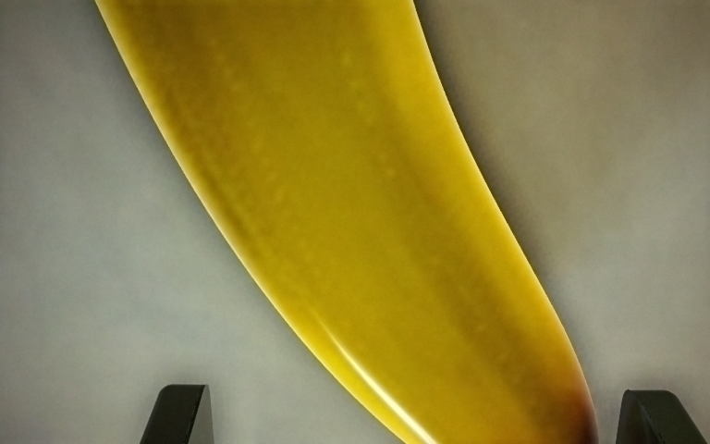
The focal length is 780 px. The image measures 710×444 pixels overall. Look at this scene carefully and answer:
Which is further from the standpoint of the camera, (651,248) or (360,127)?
(651,248)

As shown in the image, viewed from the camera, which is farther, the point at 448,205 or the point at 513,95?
the point at 513,95

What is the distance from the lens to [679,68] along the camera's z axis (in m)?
0.116

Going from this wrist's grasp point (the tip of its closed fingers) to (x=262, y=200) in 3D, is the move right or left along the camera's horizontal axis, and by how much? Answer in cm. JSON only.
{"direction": "left", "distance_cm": 1.9}

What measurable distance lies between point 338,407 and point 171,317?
0.034m

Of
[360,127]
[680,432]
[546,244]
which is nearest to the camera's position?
[360,127]

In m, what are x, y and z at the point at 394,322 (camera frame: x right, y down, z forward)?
(0.005, 0.012, 0.092)

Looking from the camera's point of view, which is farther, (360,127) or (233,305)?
(233,305)

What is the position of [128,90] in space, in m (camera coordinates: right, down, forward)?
(-0.034, -0.020, 0.117)

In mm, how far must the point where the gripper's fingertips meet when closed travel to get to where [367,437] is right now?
21

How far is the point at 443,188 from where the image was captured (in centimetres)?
9.0

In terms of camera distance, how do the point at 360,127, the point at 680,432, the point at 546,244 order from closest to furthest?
the point at 360,127
the point at 680,432
the point at 546,244

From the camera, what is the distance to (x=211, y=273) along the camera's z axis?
0.424 ft

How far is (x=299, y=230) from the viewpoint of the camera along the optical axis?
3.38 inches

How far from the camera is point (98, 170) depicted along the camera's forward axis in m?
0.122

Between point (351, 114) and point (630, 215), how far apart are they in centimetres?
6.3

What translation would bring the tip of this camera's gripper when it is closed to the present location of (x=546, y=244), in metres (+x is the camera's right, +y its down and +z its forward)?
(0.022, -0.027, 0.003)

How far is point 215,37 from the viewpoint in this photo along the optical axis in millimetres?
77

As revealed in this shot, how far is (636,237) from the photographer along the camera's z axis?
4.99 inches

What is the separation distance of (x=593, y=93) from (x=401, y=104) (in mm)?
45

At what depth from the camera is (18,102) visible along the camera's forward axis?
0.118 metres

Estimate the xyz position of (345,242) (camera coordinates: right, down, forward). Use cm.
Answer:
(-0.1, 0.2, 8.7)

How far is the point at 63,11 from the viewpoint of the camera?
11.3 centimetres

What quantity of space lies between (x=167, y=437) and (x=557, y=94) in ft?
0.243

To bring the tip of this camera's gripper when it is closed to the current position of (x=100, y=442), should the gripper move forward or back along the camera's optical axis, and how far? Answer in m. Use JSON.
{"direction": "forward", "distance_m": 0.018}

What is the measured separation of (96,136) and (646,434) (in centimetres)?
9.1
